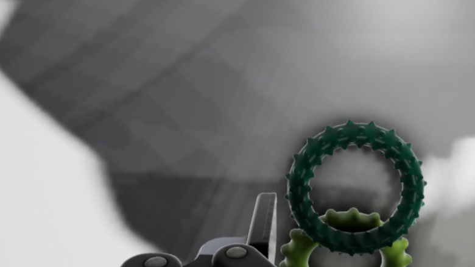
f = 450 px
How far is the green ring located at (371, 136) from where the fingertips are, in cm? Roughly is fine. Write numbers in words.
four centimetres
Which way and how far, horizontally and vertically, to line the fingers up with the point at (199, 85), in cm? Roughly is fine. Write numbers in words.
left by eight centimetres and up by four centimetres
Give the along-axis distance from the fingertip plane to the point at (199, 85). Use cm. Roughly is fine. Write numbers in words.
four centimetres
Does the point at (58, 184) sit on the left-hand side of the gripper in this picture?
yes
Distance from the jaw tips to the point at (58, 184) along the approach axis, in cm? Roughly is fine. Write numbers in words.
four centimetres
